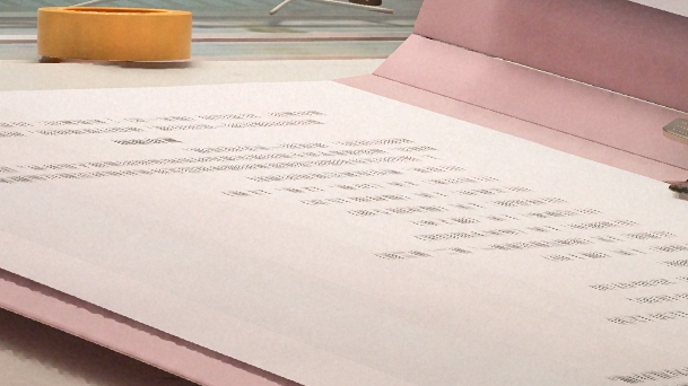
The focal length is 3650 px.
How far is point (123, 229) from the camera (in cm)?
67.1
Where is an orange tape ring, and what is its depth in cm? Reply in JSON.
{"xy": [60, 38], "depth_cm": 89.5}
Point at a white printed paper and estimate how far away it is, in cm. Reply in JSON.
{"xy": [183, 229], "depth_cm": 67.7}
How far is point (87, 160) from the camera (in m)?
0.729
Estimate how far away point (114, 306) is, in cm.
61.6
